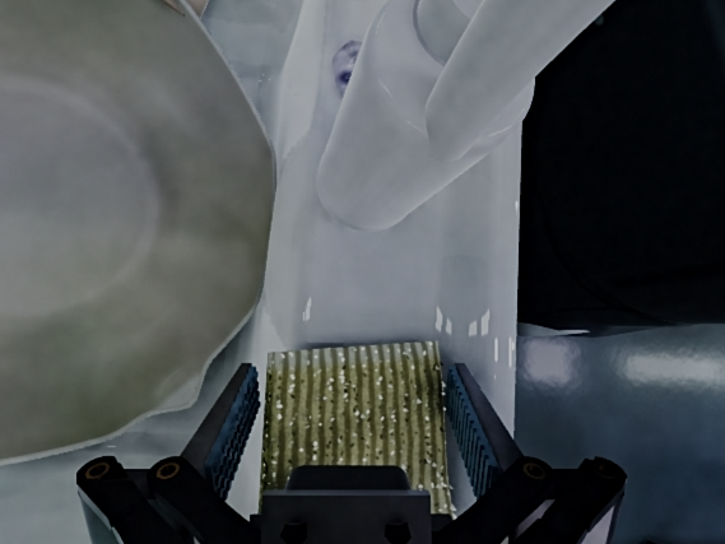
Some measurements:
i need the depth for the white tap seen at <422, 79>
(Unit: cm) No need to be exact. Reply in plain English.
The depth is 11 centimeters.
does the camera sit more than 30 centimeters from the surface at <482, 335>
no
For the surface at <131, 543> and the surface at <323, 372>, whose distance to the camera is larger? Reply in plain English.
That's the surface at <323, 372>.
Between the surface at <184, 305> and the surface at <326, 228>, which is further from where the shot was taken? Reply in plain English.
It's the surface at <184, 305>.
Distance of the surface at <635, 352> from the lens, in cm? No need to be exact. Reply in plain English.
81 centimeters, roughly.
What's the distance to the surface at <273, 358> from the camera position, in cm? No need to be exact. Reply in plain English.
18 centimeters, roughly.
What's the spatial distance between the surface at <482, 335> and the white tap seen at <422, 79>, in cm? No need to be exact. Reply in plain English.
Approximately 13 centimeters.
